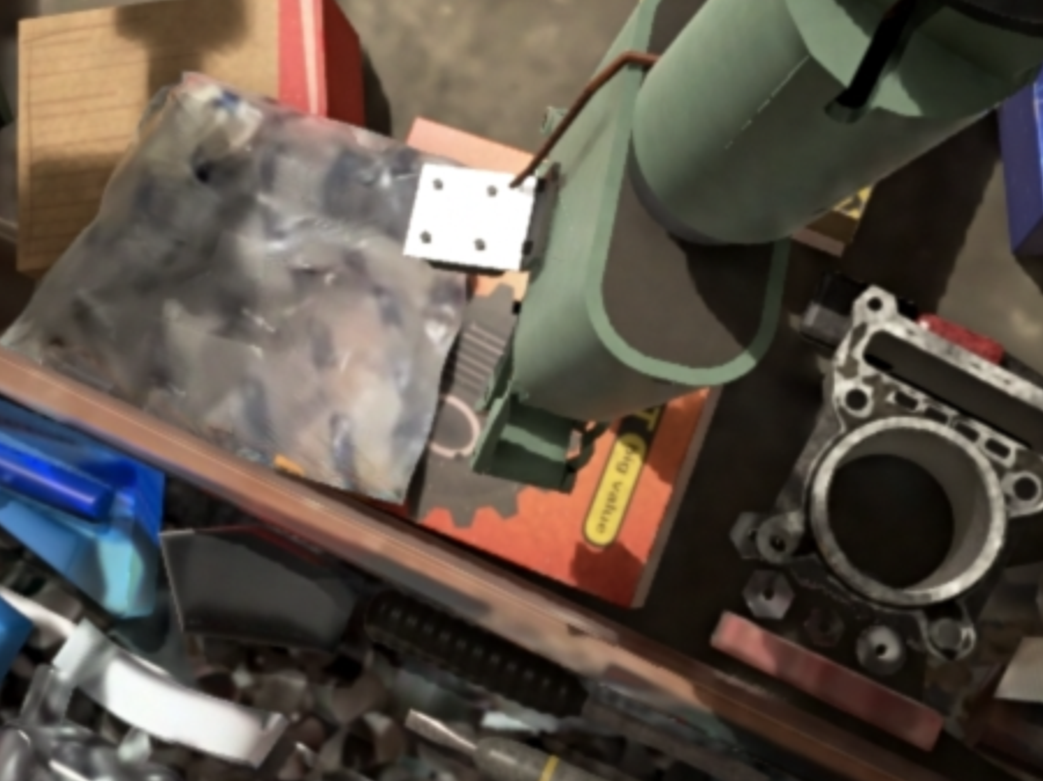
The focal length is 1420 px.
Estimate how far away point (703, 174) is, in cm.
26.8
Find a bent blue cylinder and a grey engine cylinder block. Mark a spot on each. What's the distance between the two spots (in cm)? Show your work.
Bent blue cylinder: at (63, 487), depth: about 56.7 cm
Grey engine cylinder block: at (993, 515), depth: about 53.7 cm
Gap across the image: about 36.1 cm
Depth gap = 56.7 - 53.7 = 3.0 cm
Straight-line distance = sqrt(gap across the image^2 + depth gap^2) = sqrt(36.1^2 + 3.0^2) = 36.2 cm
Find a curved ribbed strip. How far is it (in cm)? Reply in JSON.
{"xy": [1039, 675], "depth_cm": 55.5}
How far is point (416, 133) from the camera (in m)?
0.62
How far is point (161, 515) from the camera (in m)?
0.60
